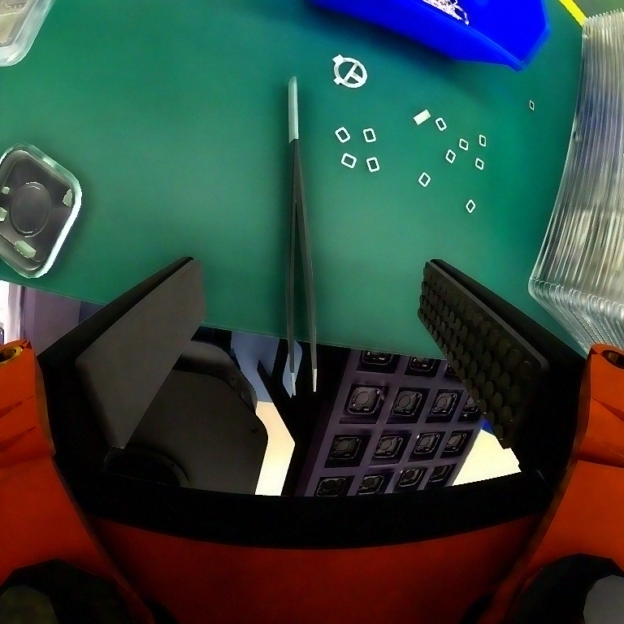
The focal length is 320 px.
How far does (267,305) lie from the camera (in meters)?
0.141

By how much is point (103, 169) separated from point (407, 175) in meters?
0.139

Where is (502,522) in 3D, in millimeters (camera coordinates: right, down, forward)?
(16, 18, 20)

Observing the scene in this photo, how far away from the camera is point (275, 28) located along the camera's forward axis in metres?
0.106

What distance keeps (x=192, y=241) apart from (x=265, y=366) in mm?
869

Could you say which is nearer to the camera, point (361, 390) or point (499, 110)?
point (499, 110)

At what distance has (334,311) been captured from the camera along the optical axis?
151 millimetres

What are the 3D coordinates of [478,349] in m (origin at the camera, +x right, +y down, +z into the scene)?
(0.036, 0.008, 0.063)

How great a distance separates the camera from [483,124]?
14.8 centimetres

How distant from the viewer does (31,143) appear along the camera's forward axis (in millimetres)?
88

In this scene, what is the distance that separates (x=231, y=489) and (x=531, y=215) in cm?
65.9

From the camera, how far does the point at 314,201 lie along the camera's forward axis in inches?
5.29

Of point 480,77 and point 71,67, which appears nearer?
point 71,67

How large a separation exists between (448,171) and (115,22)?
0.182m

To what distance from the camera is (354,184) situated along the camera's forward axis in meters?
0.137

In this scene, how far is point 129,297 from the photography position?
65 mm

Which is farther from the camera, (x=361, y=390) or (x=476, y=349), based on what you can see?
(x=361, y=390)
